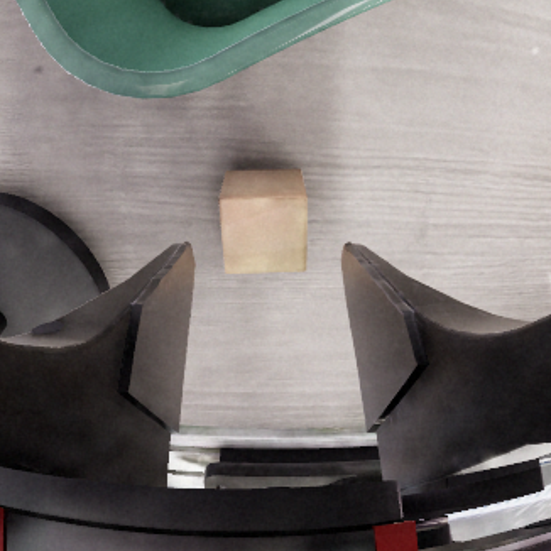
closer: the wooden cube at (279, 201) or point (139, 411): point (139, 411)
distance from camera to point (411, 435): 90 mm
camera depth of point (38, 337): 71 mm
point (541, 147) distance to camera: 169 mm
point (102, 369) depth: 74 mm
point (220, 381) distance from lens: 235 mm
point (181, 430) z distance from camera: 264 mm
